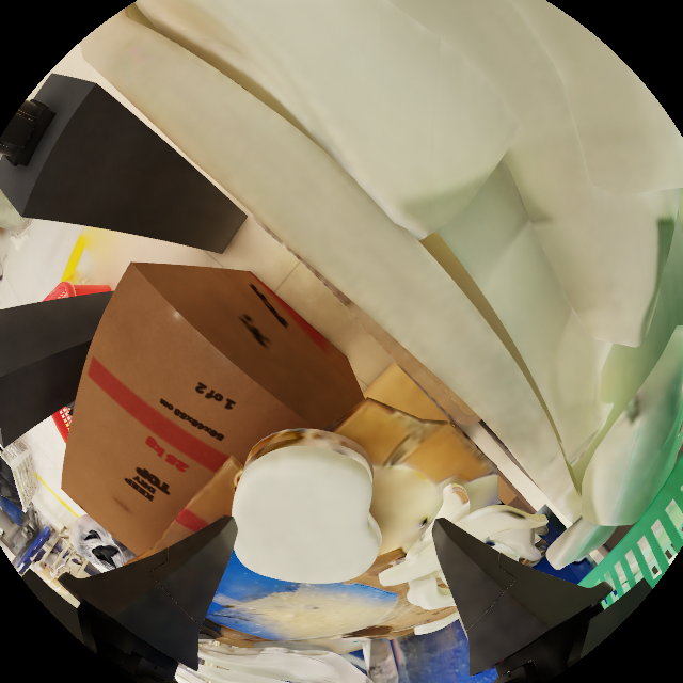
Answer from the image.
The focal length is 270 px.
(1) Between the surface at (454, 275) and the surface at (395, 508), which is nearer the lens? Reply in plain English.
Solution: The surface at (454, 275), by the look of it.
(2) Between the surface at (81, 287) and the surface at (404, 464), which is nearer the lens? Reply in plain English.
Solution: The surface at (404, 464), by the look of it.
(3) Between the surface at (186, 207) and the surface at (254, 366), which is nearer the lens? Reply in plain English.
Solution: The surface at (254, 366), by the look of it.
